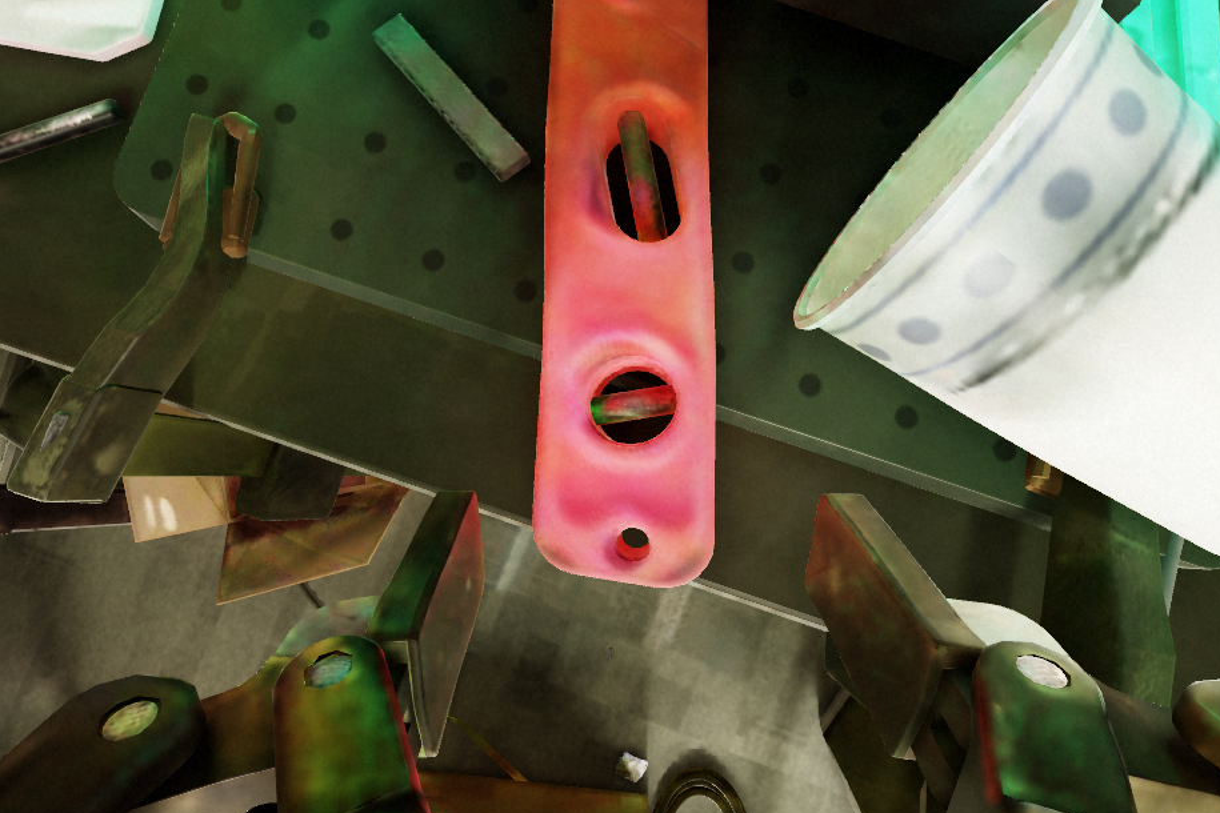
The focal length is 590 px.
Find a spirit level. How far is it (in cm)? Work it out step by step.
Position in the image: (659, 68)
Edges: (544, 241), (711, 246)
Size in pixels = √((711 − 544)² + (246 − 241)²) = 167 px
Real size ≈ 3.8 cm
Distance from the camera = focal length × real size ÷ size in pixels = 590 × 3.8 ÷ 167 = 13.4 cm
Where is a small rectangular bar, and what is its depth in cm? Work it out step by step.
Position in the image: (450, 91)
Edges: (385, 24), (517, 171)
Size in pixels = √((517 − 385)² + (171 − 24)²) = 198 px
Real size ≈ 5.3 cm
Distance from the camera = focal length × real size ÷ size in pixels = 590 × 5.3 ÷ 198 = 15.8 cm
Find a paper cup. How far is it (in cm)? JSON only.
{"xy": [1110, 196], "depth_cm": 8.6}
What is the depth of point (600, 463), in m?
0.131
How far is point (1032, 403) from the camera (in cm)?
10.3
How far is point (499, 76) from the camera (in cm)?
15.8
